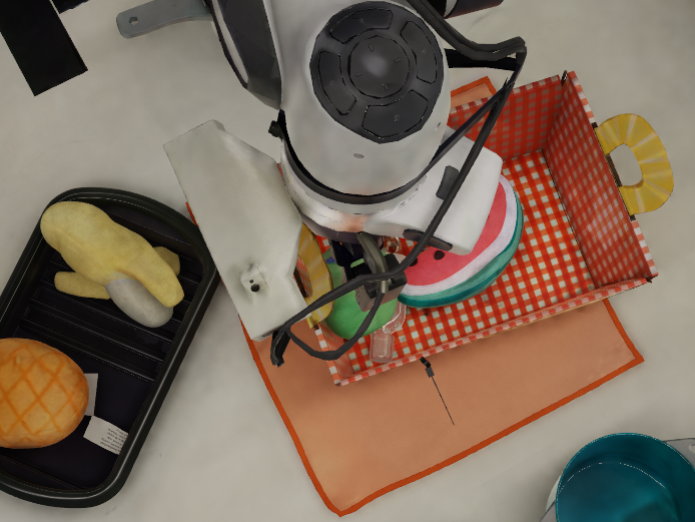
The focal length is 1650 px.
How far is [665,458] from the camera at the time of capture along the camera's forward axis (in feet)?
4.101

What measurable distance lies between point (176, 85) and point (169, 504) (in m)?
0.352

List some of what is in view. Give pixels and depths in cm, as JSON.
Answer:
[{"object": "orange pineapple plush", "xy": [2, 408], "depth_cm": 123.0}, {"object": "pale yellow plush toy", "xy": [143, 281], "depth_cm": 127.4}, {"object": "teal pot", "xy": [648, 482], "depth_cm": 129.6}]

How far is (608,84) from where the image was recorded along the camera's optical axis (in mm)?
1393

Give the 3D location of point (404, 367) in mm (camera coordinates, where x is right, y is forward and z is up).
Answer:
(45, 1321, -85)

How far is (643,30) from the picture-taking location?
1408mm

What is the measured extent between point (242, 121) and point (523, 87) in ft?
0.802

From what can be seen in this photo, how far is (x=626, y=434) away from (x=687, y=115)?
308 millimetres

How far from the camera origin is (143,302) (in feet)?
4.225

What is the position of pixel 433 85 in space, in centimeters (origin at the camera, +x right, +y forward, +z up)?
(4.3, 83.9, 8.9)

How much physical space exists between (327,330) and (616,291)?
0.720 feet

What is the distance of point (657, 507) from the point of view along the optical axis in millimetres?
1290

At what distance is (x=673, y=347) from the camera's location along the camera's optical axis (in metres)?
1.329

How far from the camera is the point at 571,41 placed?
1.404 meters

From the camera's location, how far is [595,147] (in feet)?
4.190

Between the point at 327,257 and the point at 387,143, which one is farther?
the point at 327,257

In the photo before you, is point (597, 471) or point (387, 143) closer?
point (387, 143)

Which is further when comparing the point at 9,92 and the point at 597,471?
the point at 9,92
